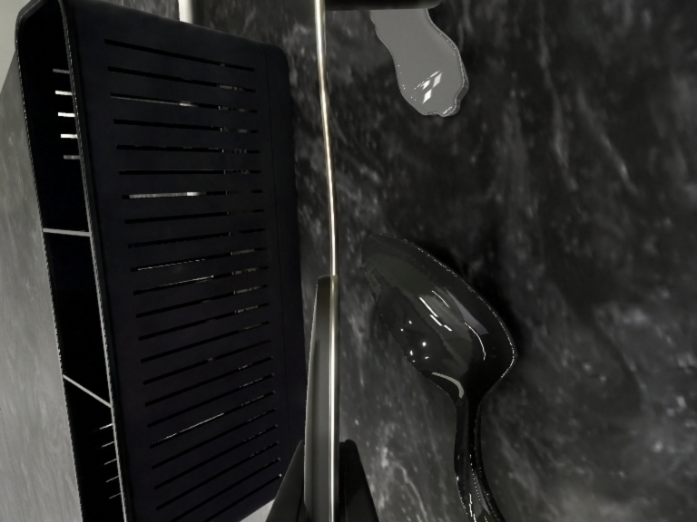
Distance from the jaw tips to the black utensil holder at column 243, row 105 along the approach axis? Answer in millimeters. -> 169 mm
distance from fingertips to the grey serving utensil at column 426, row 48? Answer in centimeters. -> 15.7 cm
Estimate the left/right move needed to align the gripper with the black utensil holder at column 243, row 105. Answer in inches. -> 1.9 in to the left
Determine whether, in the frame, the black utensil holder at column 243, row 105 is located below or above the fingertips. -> above
